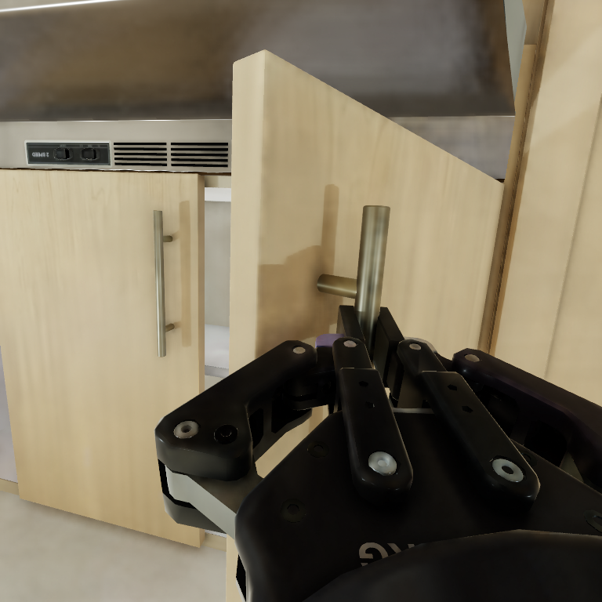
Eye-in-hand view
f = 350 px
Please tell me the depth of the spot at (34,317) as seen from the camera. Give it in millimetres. 575 mm
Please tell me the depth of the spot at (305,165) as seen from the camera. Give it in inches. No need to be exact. 6 in
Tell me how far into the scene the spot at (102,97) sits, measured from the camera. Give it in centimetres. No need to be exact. 43 cm
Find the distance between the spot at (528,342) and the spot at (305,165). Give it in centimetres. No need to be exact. 38 cm
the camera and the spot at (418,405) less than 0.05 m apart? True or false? false
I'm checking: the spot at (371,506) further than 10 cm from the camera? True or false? false
